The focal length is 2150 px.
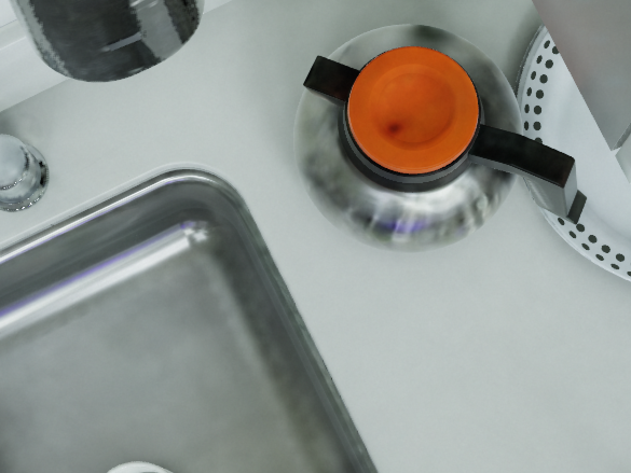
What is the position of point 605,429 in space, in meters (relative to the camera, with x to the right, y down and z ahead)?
(0.217, 0.145, 1.624)

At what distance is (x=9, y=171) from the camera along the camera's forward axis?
1.59 m

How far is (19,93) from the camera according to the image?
5.382 ft

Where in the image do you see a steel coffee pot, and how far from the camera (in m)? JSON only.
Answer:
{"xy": [467, 199], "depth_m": 1.526}

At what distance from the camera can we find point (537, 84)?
1.64 m

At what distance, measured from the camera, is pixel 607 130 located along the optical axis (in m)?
1.15

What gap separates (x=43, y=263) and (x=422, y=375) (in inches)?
12.52

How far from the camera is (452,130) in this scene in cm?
147.2

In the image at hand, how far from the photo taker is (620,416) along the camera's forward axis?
1625mm

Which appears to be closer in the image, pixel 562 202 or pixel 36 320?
pixel 562 202

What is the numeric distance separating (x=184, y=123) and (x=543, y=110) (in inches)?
10.81

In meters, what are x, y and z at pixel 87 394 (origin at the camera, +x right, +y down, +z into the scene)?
(-0.188, 0.131, 1.770)

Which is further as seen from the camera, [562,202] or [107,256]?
[107,256]

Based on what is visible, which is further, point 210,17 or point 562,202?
point 210,17

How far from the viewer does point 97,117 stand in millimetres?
1662

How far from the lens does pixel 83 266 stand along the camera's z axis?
176.7 centimetres

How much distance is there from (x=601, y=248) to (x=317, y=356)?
229 mm

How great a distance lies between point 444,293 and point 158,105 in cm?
26.5
